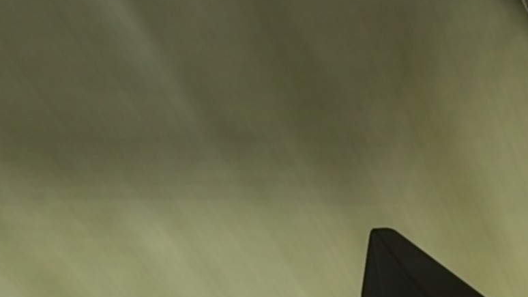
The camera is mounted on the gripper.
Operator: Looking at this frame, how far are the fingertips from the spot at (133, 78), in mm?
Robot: 40 millimetres
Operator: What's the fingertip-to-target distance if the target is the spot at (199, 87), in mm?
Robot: 40 millimetres
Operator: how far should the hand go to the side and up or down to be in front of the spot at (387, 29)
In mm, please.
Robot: Right 37 millimetres; up 17 millimetres
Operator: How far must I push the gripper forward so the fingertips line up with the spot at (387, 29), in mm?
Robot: 38 millimetres
